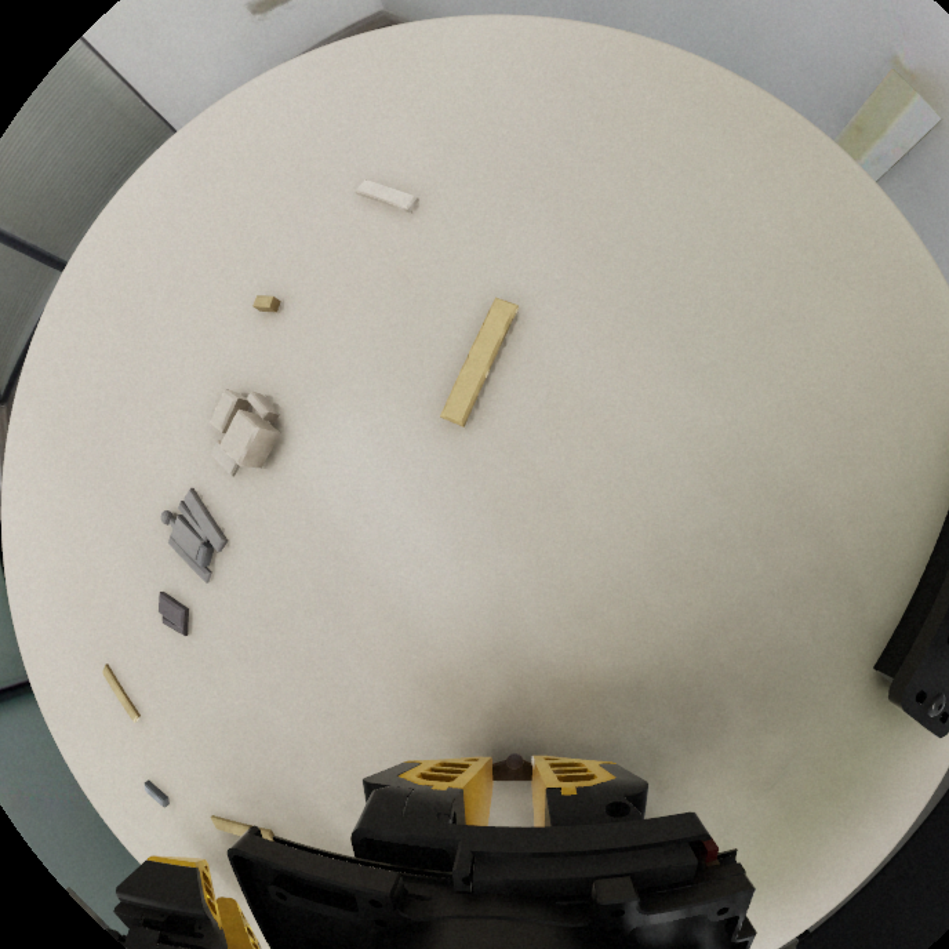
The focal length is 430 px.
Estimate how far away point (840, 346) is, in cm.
15.6
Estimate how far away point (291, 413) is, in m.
0.16
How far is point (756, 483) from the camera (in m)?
0.15
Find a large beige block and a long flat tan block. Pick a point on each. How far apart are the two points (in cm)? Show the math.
Large beige block: pixel (261, 436), depth: about 15.1 cm
Long flat tan block: pixel (490, 338), depth: about 15.7 cm
Difference across the image: about 10.1 cm
Depth difference = 15.7 - 15.1 = 0.6 cm
Total distance = sqrt(difference across the image^2 + depth difference^2) = sqrt(10.1^2 + 0.6^2) = 10.1 cm
